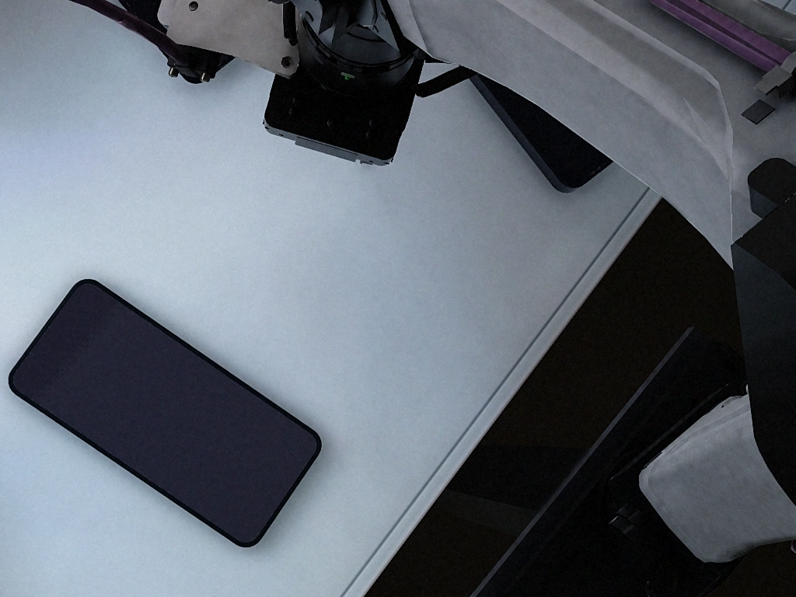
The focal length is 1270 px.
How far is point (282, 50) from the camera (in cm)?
60.0
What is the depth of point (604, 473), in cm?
71.2
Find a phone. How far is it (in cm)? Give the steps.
Pixel: (232, 466)
Edges: (42, 328), (289, 497)
Size in the image = √((289 − 42)² + (497 − 328)²) = 299 px
Real size ≈ 16.6 cm
Depth = focal length × real size / size in the image = 1270 × 16.6 / 299 = 70.5 cm
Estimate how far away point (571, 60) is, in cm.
36.4
